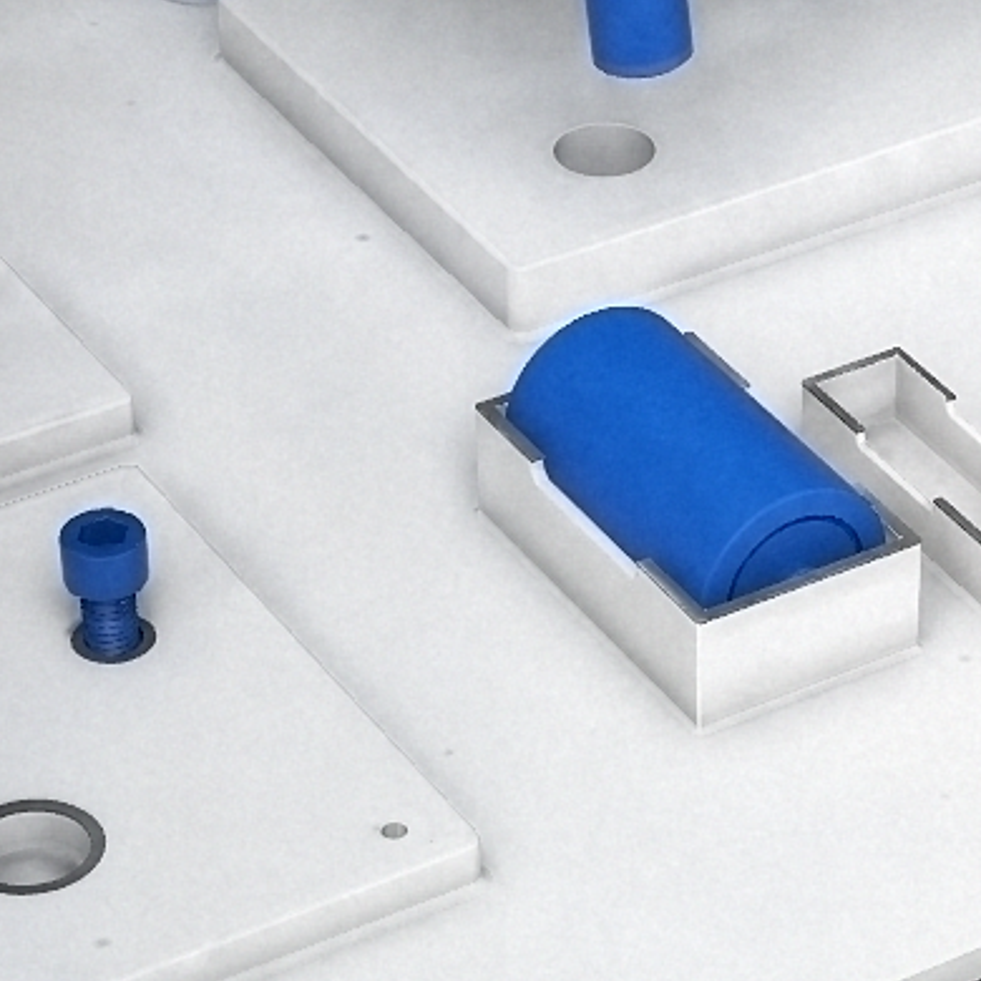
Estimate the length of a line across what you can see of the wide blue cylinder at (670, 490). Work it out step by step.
Physical size ≈ 3.1 cm
Edges: (618, 548), (754, 397)
Size in pixels = √((754 − 618)² + (548 − 397)²) = 203 px
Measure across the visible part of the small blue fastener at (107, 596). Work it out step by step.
Physical size ≈ 2.2 cm
Edges: (100, 508), (113, 656)
Size in pixels = √((113 − 100)² + (656 − 508)²) = 149 px
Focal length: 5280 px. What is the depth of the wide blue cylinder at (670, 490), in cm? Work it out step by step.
Depth = focal length × physical size / size in pixels = 5280 × 3.1 / 203 = 80.6 cm
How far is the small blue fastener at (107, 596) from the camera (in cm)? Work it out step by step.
Depth = focal length × physical size / size in pixels = 5280 × 2.2 / 149 = 78.0 cm
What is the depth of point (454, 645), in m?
0.794
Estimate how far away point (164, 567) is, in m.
0.795
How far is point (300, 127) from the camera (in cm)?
90.7
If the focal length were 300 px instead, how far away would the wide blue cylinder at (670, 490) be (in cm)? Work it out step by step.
Depth = focal length × physical size / size in pixels = 300 × 3.1 / 203 = 4.6 cm
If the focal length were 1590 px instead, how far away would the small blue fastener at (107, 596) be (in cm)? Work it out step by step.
Depth = focal length × physical size / size in pixels = 1590 × 2.2 / 149 = 23.5 cm
